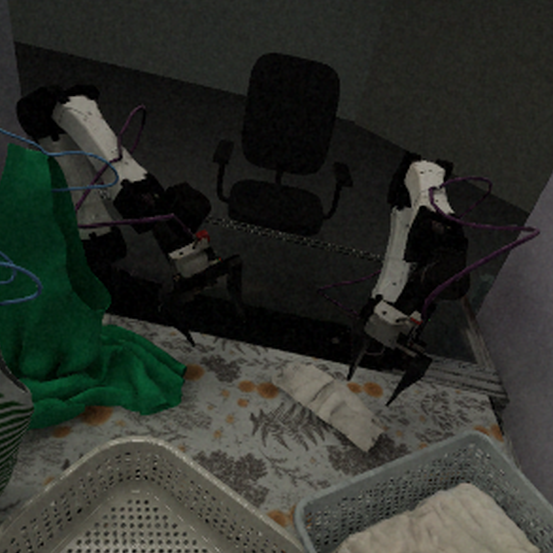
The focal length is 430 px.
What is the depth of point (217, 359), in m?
0.863
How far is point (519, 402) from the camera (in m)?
0.904
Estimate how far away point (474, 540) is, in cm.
59.6
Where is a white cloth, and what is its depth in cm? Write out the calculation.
Location: (316, 387)
Edge pixels: (287, 368), (377, 437)
Size in the image = sqrt((377 - 287)**2 + (437 - 368)**2) = 113 px
Physical size ~ 20.5 cm
Distance from the camera = focal length * physical size / size in the image = 430 * 20.5 / 113 = 78.0 cm
